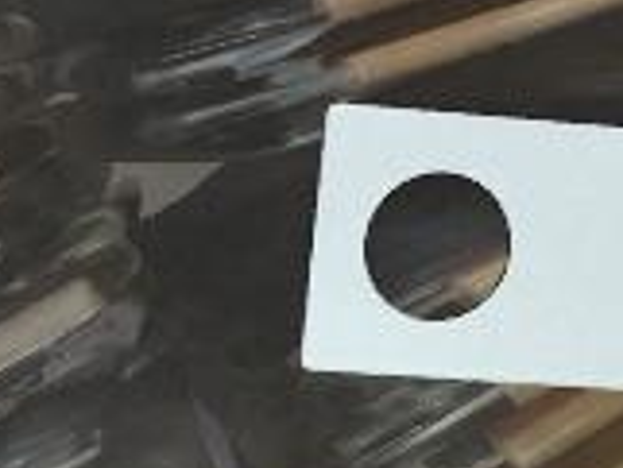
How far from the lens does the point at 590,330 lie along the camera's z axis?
0.25 metres

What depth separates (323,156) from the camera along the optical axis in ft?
0.76

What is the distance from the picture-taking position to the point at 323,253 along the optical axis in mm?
233

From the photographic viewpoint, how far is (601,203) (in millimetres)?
243

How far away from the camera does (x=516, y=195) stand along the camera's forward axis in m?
0.24

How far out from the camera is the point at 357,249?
0.770 ft

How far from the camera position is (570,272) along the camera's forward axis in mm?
244

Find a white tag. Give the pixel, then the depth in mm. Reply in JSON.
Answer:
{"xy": [609, 249], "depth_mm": 245}

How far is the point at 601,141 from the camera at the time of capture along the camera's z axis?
24.2 cm
